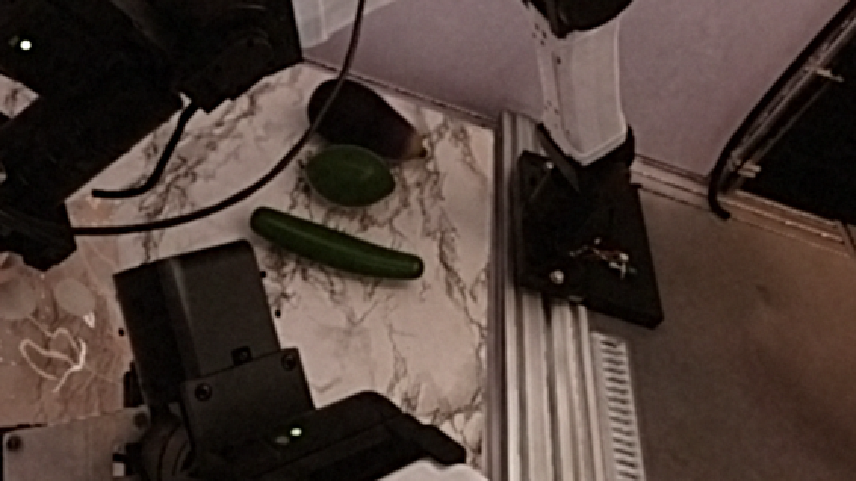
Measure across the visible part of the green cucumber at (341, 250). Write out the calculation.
Physical size ≈ 16.8 cm
Edges: (248, 220), (420, 276)
Apparent size = √((420 − 248)² + (276 − 220)²) = 181 px
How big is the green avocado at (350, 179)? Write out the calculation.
Physical size ≈ 7.1 cm
Edges: (328, 146), (368, 206)
Apparent size = √((368 − 328)² + (206 − 146)²) = 72 px
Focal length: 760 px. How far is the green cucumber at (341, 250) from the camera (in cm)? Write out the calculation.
Distance = focal length × physical size / apparent size = 760 × 16.8 / 181 = 70.5 cm
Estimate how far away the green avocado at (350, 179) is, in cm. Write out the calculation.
Distance = focal length × physical size / apparent size = 760 × 7.1 / 72 = 74.9 cm
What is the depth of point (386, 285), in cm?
72.5
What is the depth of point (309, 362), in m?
0.640
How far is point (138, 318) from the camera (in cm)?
31.3
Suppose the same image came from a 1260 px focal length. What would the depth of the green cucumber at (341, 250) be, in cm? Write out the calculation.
Distance = focal length × physical size / apparent size = 1260 × 16.8 / 181 = 117.0 cm
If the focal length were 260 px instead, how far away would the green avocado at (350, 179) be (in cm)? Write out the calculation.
Distance = focal length × physical size / apparent size = 260 × 7.1 / 72 = 25.6 cm
